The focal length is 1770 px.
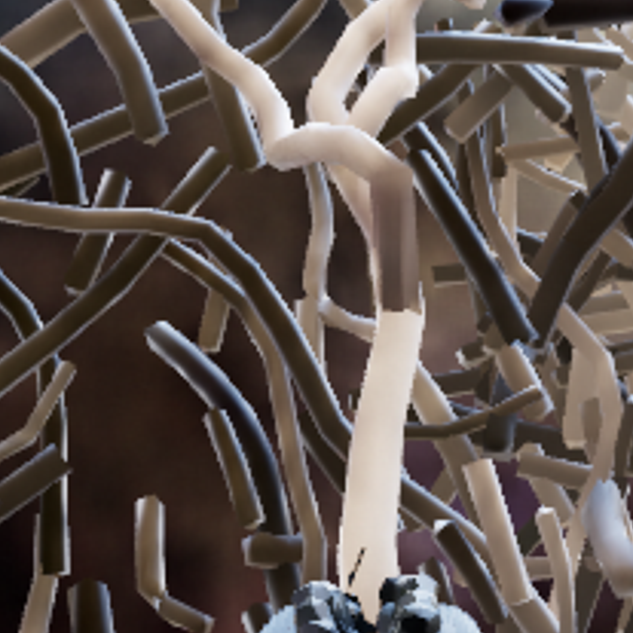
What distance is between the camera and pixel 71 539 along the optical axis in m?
0.213

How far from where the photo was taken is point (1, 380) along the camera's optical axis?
0.159 m

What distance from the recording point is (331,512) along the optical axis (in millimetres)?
215

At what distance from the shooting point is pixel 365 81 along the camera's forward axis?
0.764ft

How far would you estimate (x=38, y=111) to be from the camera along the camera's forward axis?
16.4 centimetres

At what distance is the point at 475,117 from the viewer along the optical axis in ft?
0.632

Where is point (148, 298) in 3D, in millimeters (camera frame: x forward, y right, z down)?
(238, -22, -2)

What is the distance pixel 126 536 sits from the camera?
213 mm

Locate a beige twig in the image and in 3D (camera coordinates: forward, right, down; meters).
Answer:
[396,246], at (0.113, 0.005, -0.005)

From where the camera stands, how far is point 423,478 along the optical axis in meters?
0.218
